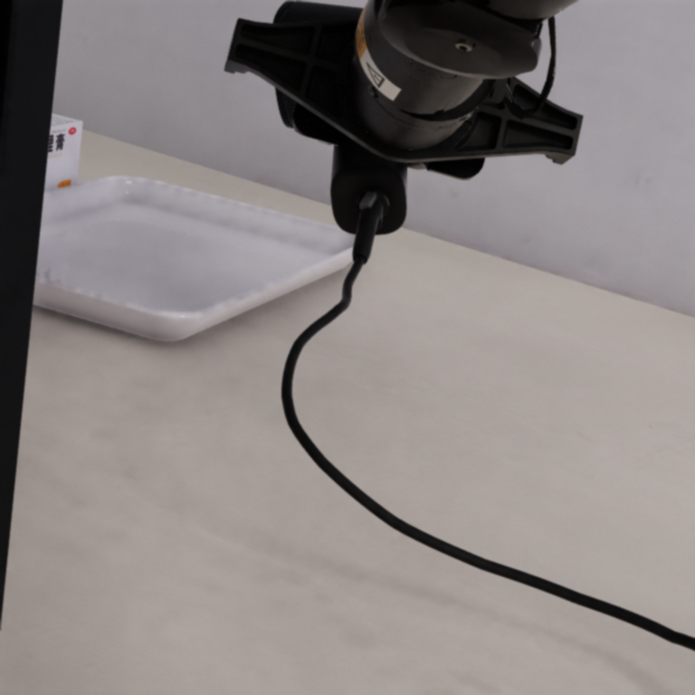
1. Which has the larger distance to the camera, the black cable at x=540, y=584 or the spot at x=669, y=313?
spot at x=669, y=313
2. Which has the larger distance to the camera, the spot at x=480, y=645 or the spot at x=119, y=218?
spot at x=119, y=218
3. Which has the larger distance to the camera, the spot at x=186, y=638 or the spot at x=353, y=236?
spot at x=353, y=236
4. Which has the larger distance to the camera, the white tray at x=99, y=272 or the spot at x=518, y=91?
white tray at x=99, y=272
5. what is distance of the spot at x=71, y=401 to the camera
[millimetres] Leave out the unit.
738
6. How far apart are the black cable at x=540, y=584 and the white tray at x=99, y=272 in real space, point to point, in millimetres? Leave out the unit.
420
